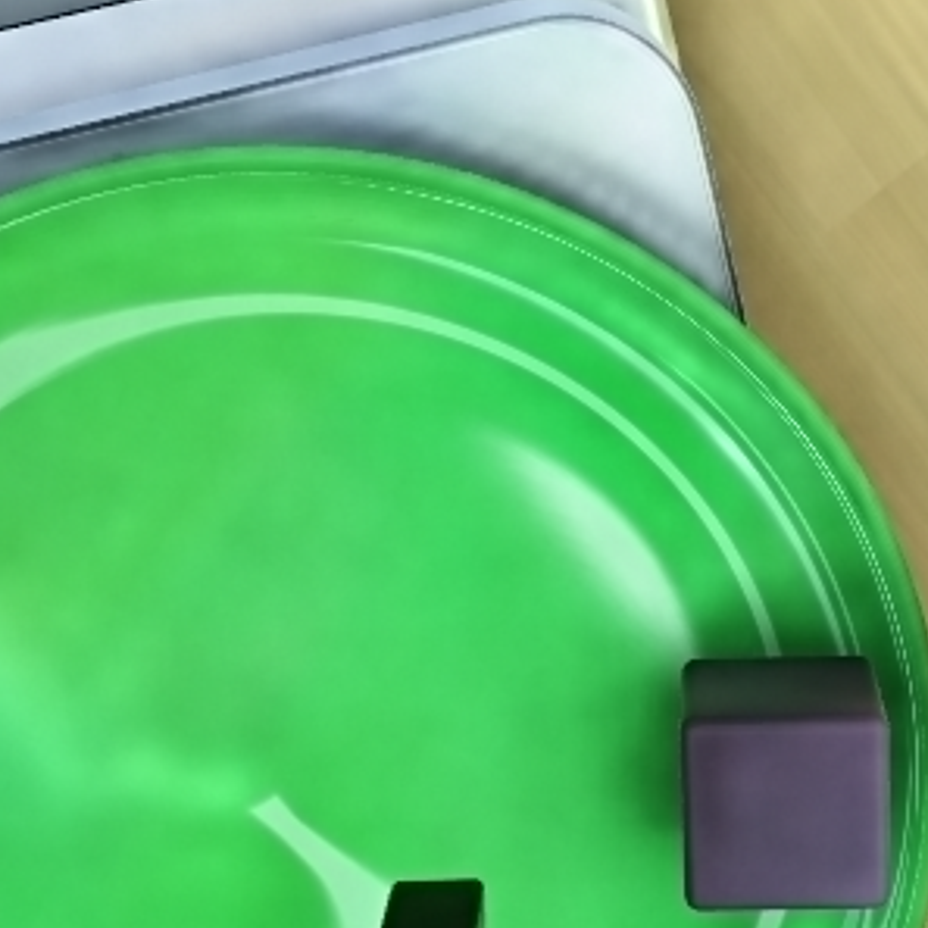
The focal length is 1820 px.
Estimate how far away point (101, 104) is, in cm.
23.5
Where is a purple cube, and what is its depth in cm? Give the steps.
Pixel: (826, 813)
Endpoints: (782, 656), (788, 908)
Size in pixels = sqrt((788 - 782)^2 + (908 - 656)^2) = 252 px
Actual size: about 3.3 cm
Depth = focal length * actual size / size in pixels = 1820 * 3.3 / 252 = 23.8 cm
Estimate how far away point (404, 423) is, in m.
0.237
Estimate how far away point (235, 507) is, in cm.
23.5
